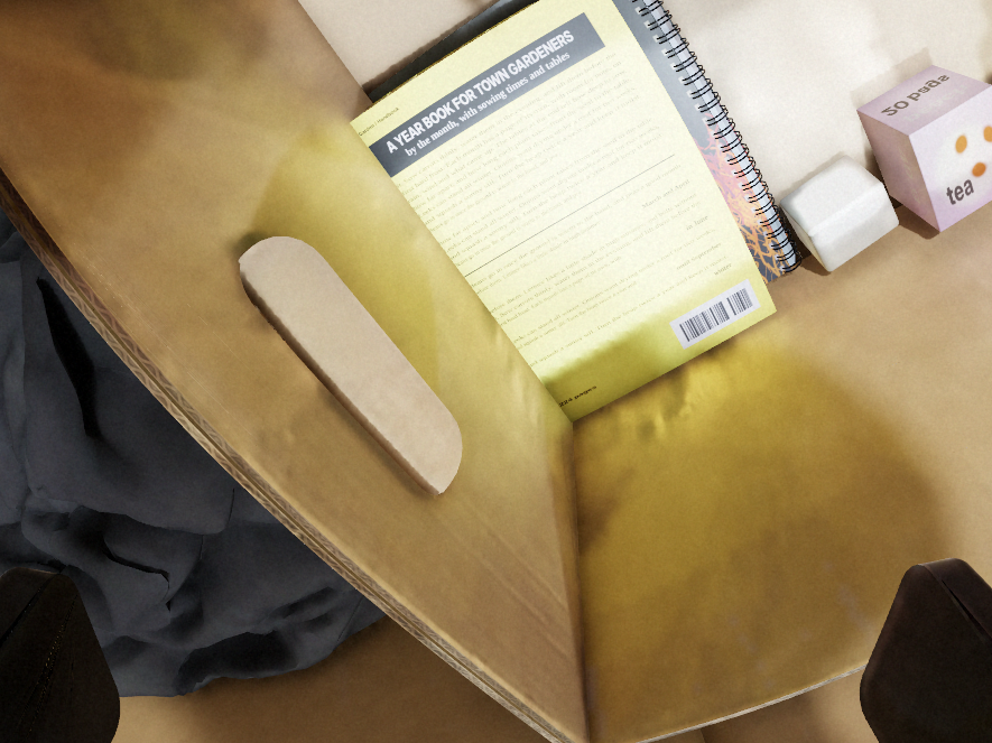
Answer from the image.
1. The yellow book at x=508, y=196: lateral and vertical shift needed to align the TCP?
right: 1.9 cm, up: 1.9 cm
2. How far off is the small white block from whoever took this picture?
31.4 cm
3. How do I reposition the tool tip sideways and up or down so it's aimed at the small white block?
right: 19.8 cm, up: 2.2 cm
4. I want to know the distance between the gripper fingertips and the spot at pixel x=715, y=59.
33.2 cm
